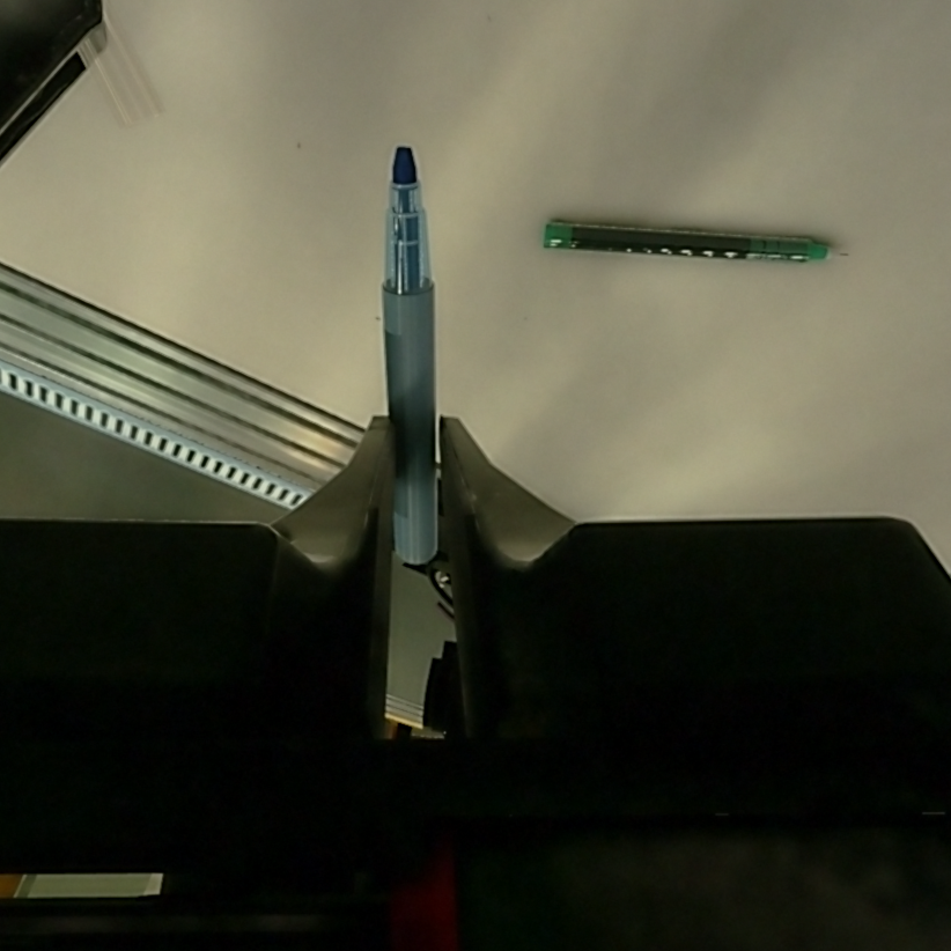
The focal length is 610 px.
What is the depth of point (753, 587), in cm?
3.3
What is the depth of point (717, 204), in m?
0.25
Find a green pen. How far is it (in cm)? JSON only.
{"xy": [757, 247], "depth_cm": 25.3}
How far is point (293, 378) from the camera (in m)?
0.38
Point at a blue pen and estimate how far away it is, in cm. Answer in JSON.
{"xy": [410, 227], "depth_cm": 11.5}
